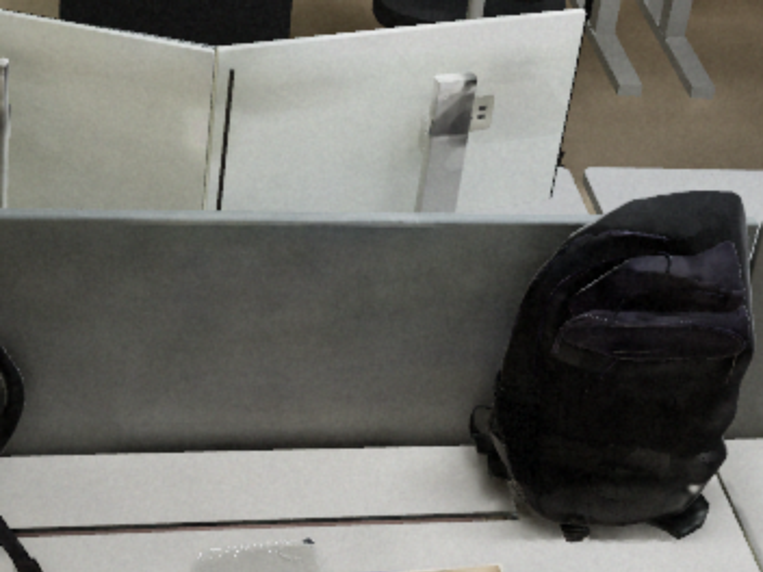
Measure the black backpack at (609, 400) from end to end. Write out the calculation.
True span ≈ 53.7 cm
Edges: (564, 539), (679, 192)
Span in the image = √((679 - 564)² + (539 - 192)²) = 366 px
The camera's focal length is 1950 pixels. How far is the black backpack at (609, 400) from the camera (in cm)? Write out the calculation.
Depth = focal length · true span / span in the image = 1950 · 53.7 / 366 = 286.1 cm
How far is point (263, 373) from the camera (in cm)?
283.9
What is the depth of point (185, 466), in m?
2.844
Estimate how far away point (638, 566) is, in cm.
283.6
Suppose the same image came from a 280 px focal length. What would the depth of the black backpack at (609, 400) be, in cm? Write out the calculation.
Depth = focal length · true span / span in the image = 280 · 53.7 / 366 = 41.1 cm
